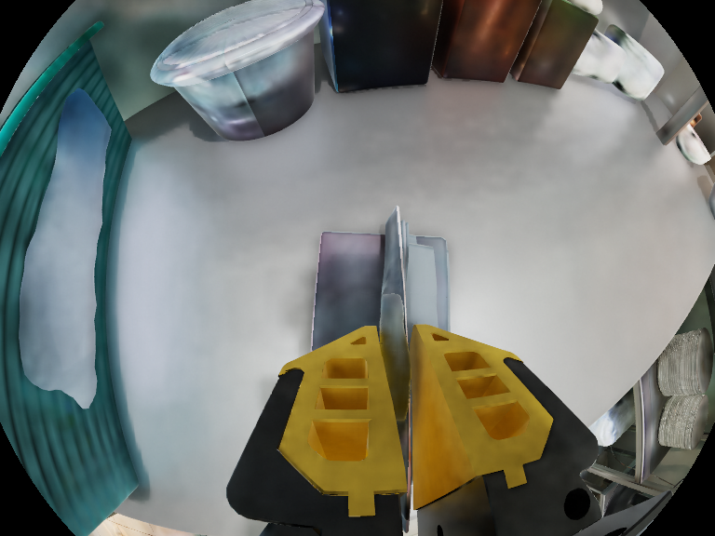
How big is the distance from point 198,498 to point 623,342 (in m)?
0.349

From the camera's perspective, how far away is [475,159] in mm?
187

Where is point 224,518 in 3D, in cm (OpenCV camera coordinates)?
(-9.1, 17.3, 11.0)

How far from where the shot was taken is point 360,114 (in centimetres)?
20.1

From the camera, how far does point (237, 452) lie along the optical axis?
0.419 feet

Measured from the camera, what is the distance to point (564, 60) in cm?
18.2

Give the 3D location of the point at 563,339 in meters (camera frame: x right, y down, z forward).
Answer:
(0.144, 0.050, 0.144)

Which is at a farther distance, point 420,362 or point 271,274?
point 271,274

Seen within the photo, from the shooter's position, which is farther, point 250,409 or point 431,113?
point 431,113

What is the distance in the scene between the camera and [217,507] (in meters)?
0.113

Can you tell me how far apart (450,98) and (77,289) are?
0.351m

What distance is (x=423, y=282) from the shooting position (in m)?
0.149

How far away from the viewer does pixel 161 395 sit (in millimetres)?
137

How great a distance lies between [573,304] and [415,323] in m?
0.129

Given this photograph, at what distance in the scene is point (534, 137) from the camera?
0.651 ft

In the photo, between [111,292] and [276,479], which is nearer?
[276,479]

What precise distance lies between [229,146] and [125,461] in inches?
10.81
